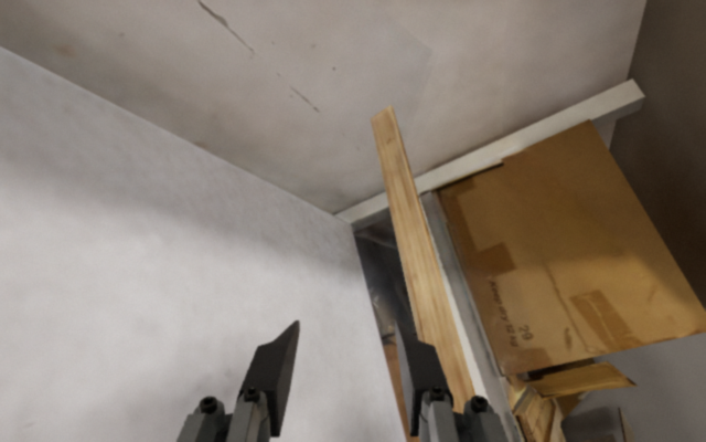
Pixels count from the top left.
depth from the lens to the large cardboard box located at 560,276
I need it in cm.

68.0cm

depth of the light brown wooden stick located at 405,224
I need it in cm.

37.0cm

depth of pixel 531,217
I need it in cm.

72.9cm

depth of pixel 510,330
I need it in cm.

69.9cm

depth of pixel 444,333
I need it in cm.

29.7cm

